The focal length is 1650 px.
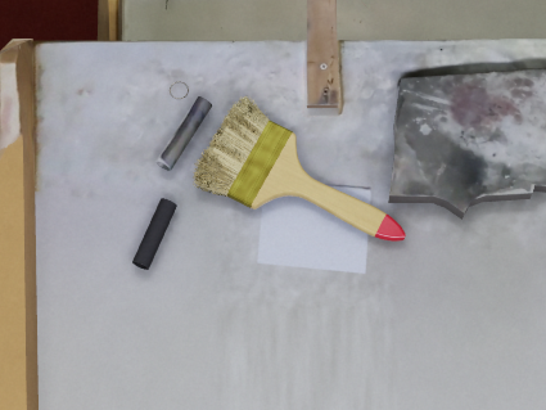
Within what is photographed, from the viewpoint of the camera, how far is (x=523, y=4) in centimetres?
160.2

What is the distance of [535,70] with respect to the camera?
4.738 feet

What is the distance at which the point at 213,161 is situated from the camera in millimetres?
1415

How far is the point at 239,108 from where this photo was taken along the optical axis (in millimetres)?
1426

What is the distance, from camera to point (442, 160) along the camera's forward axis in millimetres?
1416

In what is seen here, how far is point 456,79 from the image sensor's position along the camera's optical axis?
4.725ft

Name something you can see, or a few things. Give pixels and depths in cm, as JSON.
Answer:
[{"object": "dark tube", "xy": [158, 225], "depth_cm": 140.2}, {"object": "dark slab", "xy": [457, 167], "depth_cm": 141.4}, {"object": "wide flat brush", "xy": [240, 163], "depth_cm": 142.0}]

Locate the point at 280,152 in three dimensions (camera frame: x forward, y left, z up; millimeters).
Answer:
(1424, -7, 46)

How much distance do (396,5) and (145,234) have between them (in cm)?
37.3

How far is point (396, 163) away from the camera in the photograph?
1.414m

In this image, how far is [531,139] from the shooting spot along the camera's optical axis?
1.424m

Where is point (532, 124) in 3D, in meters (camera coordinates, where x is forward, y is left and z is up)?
(1.428, -0.225, 0.070)
